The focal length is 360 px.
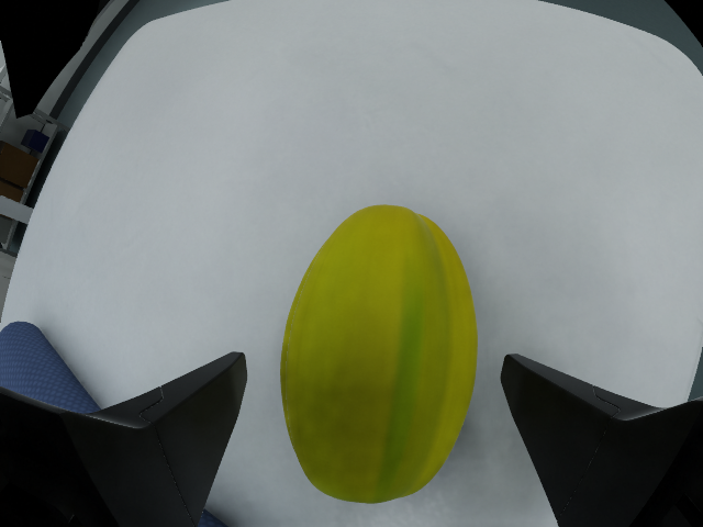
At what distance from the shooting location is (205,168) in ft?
0.699

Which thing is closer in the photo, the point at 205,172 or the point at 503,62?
the point at 503,62

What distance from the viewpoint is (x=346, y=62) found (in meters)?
0.199

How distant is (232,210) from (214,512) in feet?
0.573

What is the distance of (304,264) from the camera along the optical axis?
17.3 cm

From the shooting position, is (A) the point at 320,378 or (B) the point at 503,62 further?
(B) the point at 503,62

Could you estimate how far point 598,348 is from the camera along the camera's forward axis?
0.121 meters

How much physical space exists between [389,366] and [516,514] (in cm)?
10.6

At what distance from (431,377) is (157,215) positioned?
21.1 centimetres

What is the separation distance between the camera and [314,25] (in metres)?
0.220

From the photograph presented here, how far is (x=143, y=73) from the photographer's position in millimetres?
289

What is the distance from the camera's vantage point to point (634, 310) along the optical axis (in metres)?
0.119

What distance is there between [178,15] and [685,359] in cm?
51.7

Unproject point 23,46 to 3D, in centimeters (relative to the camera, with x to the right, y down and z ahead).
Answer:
(-1.4, -0.9, 0.8)

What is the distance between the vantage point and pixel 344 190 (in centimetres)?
17.6

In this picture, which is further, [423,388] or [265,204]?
[265,204]

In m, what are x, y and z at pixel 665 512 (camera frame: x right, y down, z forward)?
(0.062, 0.049, 0.038)

